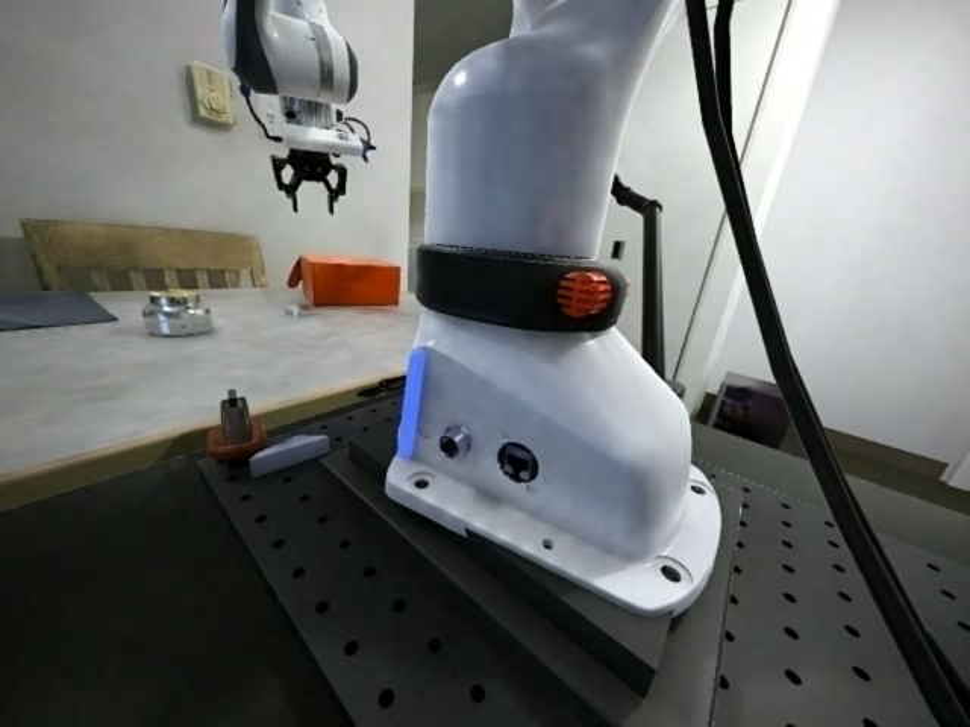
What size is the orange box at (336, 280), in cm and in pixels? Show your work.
Real size: about 30.6 cm
Edges: (289, 278), (399, 285)
Apparent size = sqrt((399 - 289)^2 + (285 - 278)^2) = 110 px
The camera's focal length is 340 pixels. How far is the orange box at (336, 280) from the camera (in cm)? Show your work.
Depth = focal length * real size / apparent size = 340 * 30.6 / 110 = 94.6 cm
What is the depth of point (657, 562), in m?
0.163
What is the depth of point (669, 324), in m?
1.888
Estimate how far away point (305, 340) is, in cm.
57.2
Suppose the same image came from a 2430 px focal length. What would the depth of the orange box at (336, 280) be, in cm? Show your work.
Depth = focal length * real size / apparent size = 2430 * 30.6 / 110 = 676.0 cm
